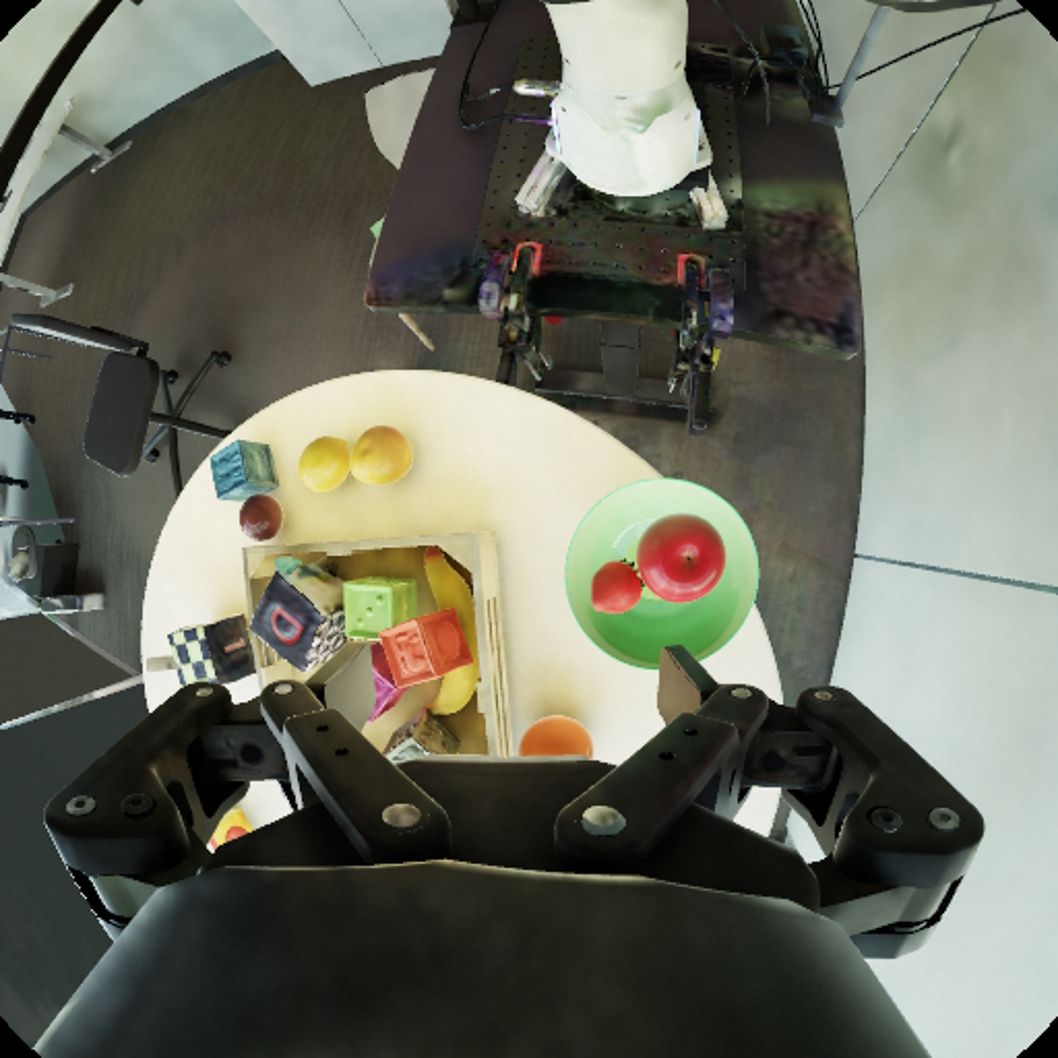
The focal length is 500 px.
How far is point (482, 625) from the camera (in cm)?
43.2
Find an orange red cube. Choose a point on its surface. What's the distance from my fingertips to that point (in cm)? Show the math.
Where the fingertips would meet: pixel (522, 665), depth ~ 15.6 cm
Orange red cube: pixel (434, 658), depth ~ 40.7 cm
Forward = object depth - fingertip depth = 40.7 - 15.6 = 25.1 cm
Right of the fingertips ~ -7.8 cm
Down from the fingertips ~ 6.6 cm
Total distance = sqrt(forward**2 + right**2 + down**2) = sqrt(25.1**2 + (-7.8)**2 + 6.6**2) = 27.1 cm
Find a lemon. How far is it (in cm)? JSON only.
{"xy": [327, 472], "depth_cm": 47.2}
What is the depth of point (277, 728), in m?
0.082
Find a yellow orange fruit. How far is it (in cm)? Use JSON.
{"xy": [375, 451], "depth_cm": 45.1}
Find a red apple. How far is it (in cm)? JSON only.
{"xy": [687, 573], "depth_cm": 37.3}
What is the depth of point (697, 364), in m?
0.524
